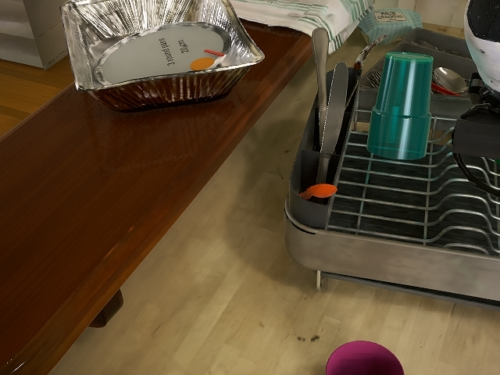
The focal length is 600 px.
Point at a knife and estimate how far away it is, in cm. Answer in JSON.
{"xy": [340, 105], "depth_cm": 74.8}
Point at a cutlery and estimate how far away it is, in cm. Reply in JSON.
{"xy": [452, 83], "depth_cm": 107.7}
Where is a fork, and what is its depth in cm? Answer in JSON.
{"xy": [357, 66], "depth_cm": 86.8}
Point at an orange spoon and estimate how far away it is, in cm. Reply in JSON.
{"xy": [313, 190], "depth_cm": 64.8}
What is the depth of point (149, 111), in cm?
81.4
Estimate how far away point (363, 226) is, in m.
0.80
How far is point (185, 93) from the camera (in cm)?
79.2
